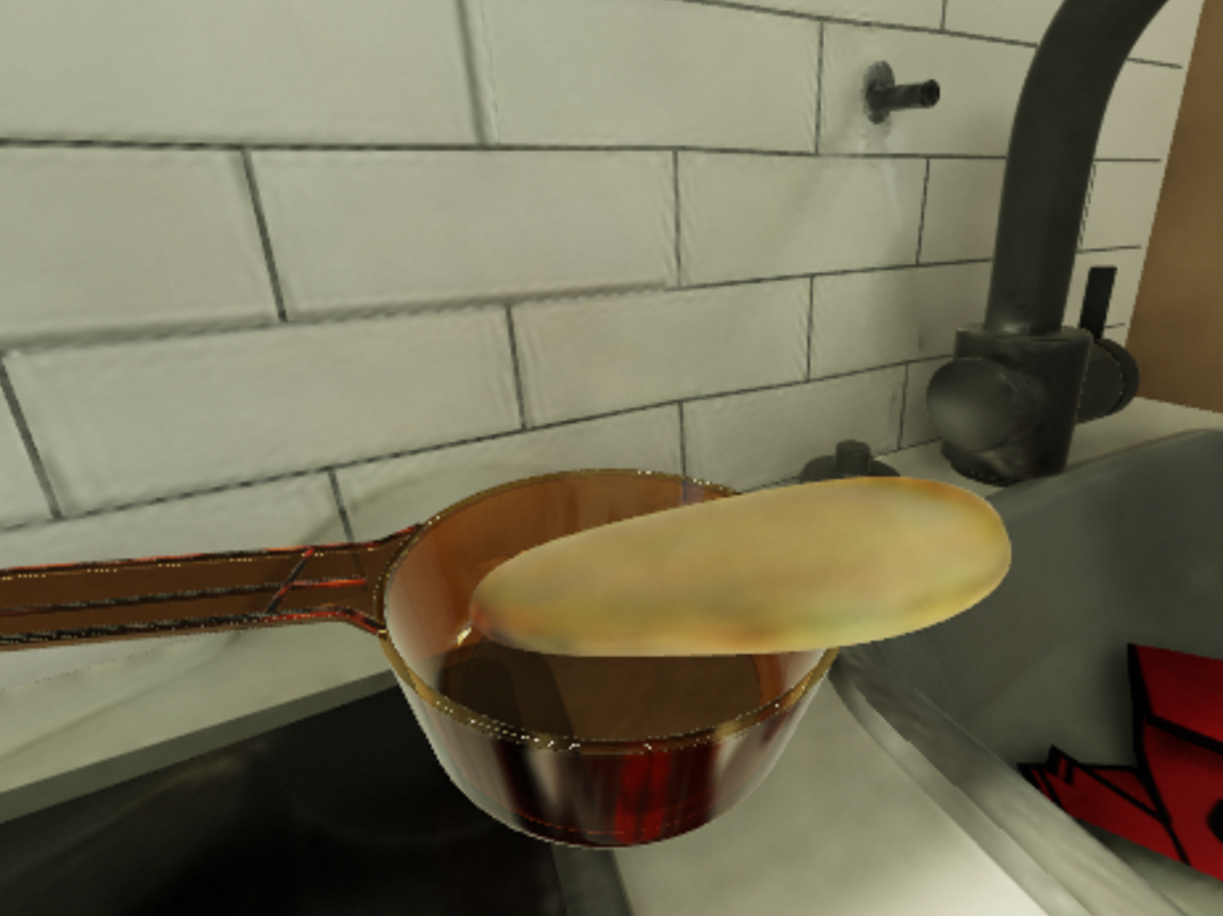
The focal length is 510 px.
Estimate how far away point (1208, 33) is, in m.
0.217
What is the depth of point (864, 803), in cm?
8.1
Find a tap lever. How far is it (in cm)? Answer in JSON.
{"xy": [1099, 274], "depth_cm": 18.3}
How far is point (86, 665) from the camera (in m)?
0.118
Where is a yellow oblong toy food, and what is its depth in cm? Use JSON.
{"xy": [861, 565], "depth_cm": 6.3}
